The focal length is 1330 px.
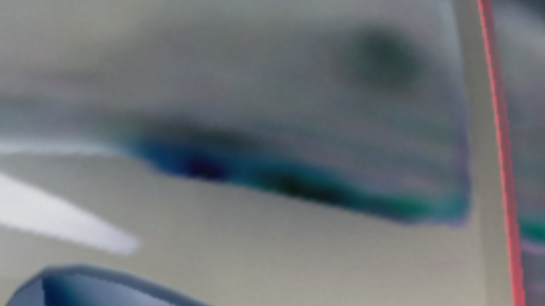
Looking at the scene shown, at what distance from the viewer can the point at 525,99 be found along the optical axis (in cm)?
12.2

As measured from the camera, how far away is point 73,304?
106 millimetres

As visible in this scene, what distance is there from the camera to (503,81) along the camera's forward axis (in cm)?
12.3

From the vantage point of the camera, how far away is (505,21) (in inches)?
4.87

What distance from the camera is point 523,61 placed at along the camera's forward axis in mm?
123

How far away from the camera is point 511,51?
0.404 ft

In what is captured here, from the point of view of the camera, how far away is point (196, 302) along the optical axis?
0.110 metres
